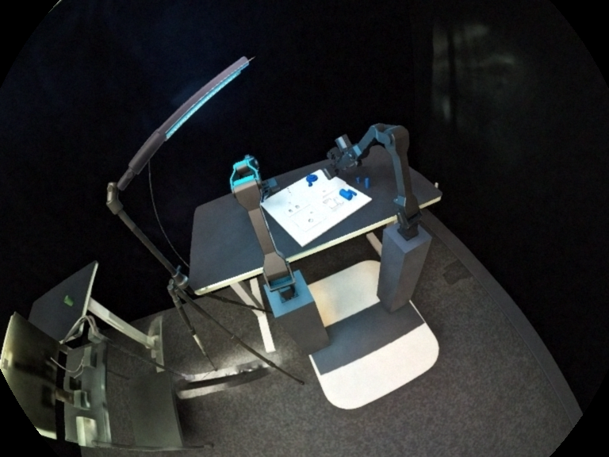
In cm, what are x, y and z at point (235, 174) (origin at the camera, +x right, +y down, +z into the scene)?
(-20.5, -15.8, 64.8)

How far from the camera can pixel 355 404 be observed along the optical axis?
862mm

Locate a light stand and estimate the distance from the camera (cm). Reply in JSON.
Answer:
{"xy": [158, 135], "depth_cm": 52.2}

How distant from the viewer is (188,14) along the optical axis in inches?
30.48

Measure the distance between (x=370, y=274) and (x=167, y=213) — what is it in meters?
1.513

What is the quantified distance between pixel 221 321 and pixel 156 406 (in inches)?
33.67

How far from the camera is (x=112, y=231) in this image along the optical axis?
1.429 m

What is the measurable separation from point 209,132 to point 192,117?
0.160m

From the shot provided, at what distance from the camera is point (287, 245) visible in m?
0.907

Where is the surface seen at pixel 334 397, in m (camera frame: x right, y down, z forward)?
(0.144, 0.822, 0.906)

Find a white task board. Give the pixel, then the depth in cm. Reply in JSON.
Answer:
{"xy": [312, 218], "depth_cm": 96.5}

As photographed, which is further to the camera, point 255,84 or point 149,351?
point 149,351

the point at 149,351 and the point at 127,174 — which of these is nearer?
the point at 127,174

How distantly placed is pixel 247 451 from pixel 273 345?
78.4 cm

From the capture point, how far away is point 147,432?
0.785m

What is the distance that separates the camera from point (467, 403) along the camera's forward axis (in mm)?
862

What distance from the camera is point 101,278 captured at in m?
1.587

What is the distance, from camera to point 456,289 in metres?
1.418
